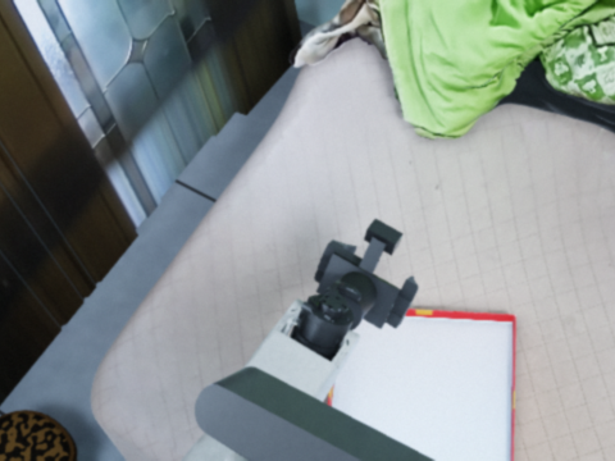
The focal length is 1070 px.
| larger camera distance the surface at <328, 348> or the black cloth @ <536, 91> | The black cloth @ <536, 91> |
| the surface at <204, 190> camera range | 2.3 m |
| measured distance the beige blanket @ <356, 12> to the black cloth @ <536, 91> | 0.3 m |
